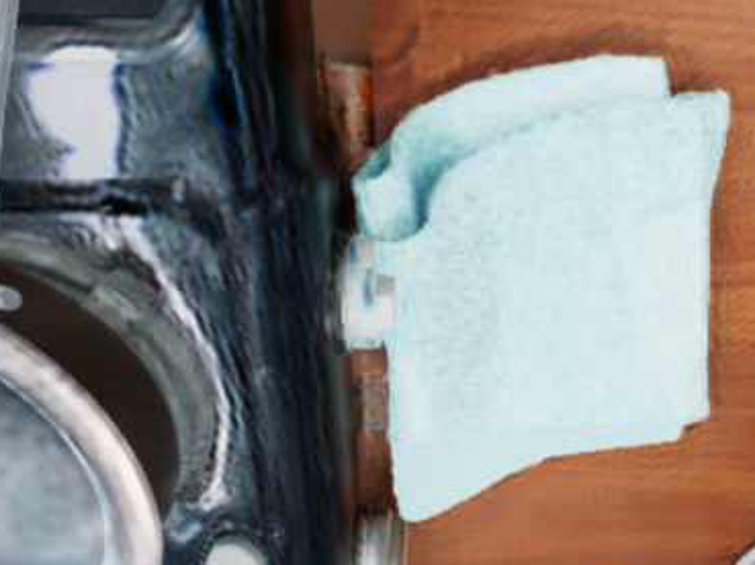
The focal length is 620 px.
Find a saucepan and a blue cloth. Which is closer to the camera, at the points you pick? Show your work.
Saucepan: at (134, 396), depth ≈ 12.3 cm
Blue cloth: at (510, 277), depth ≈ 17.6 cm
Compare the depths: 12.3 < 17.6
Closer: saucepan
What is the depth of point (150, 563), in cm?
11.8
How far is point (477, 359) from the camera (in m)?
0.18
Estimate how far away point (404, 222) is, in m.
0.16
